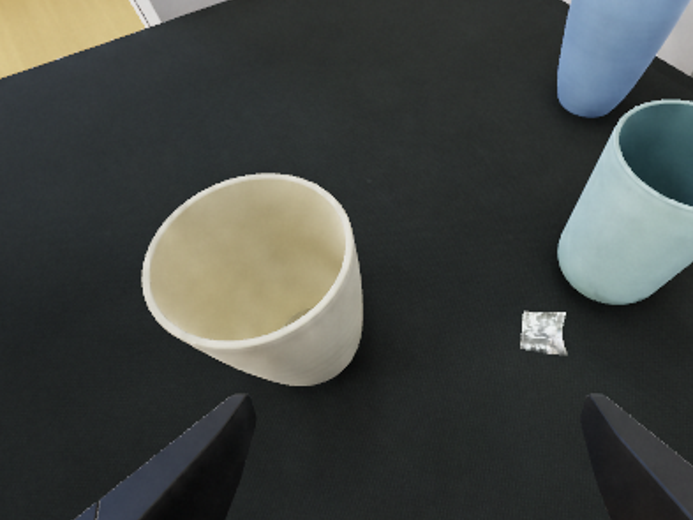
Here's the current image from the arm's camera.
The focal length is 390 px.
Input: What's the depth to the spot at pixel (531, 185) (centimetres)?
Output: The camera is 28.4 cm from the spot at pixel (531, 185).
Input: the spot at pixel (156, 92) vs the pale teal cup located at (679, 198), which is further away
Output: The spot at pixel (156, 92) lies farther out.
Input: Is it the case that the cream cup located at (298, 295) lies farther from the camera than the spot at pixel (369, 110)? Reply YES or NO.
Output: NO
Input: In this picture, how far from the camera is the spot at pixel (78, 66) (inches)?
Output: The camera is 17.5 in from the spot at pixel (78, 66).
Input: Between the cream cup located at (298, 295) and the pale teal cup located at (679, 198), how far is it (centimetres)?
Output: Best guess: 23.3 cm.
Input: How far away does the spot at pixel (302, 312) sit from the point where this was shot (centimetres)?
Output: I'd say 25.7 cm.
